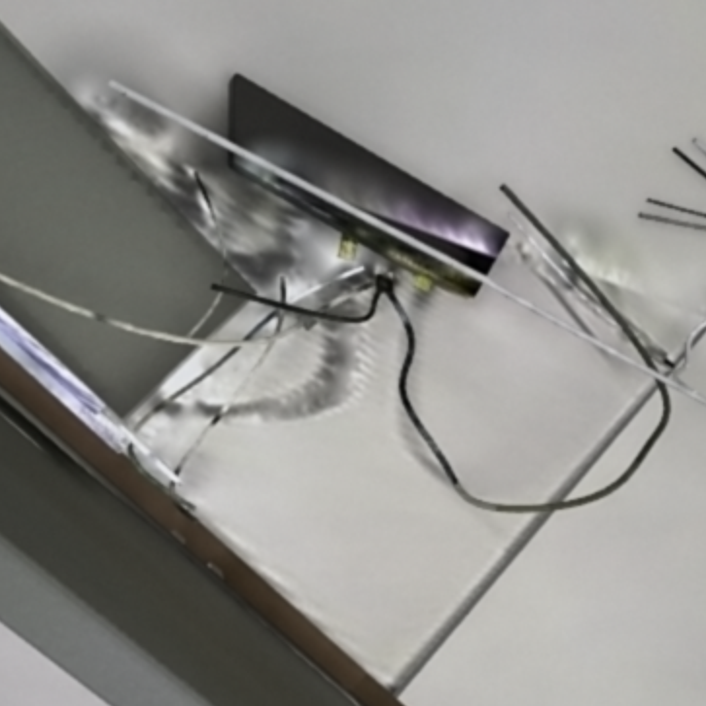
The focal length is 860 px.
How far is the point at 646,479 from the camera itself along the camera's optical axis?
89.8 centimetres

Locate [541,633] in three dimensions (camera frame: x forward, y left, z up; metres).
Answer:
(0.861, -0.195, -0.290)

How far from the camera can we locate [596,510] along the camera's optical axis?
878 millimetres

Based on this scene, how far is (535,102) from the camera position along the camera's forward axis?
0.840m

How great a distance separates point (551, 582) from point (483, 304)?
0.297 metres

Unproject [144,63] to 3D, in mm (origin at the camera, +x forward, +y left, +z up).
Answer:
(724, 166, 234)

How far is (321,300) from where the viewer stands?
777mm

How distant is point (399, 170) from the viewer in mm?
769

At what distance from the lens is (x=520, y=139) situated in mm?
836

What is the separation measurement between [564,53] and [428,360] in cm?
33.6

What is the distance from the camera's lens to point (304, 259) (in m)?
0.770

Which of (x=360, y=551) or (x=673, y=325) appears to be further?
(x=673, y=325)

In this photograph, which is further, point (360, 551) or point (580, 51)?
point (580, 51)

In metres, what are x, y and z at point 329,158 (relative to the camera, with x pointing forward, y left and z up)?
(0.748, 0.019, 0.166)

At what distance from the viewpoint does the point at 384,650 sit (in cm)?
80.6

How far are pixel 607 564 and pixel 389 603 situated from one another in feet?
0.819

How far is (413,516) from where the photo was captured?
81.1cm

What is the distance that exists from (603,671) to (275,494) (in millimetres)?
419

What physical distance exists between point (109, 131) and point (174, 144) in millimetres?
50

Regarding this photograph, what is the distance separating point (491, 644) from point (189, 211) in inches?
19.93
